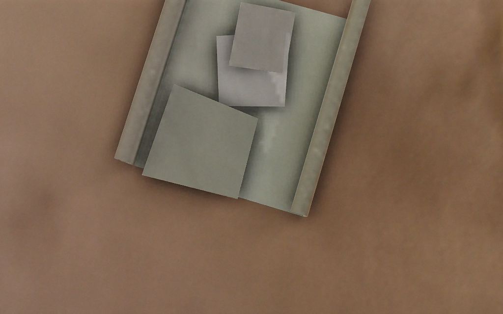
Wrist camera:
The span of the flat square scrap at pixel <187, 149> from edge to edge is 2.5 centimetres.
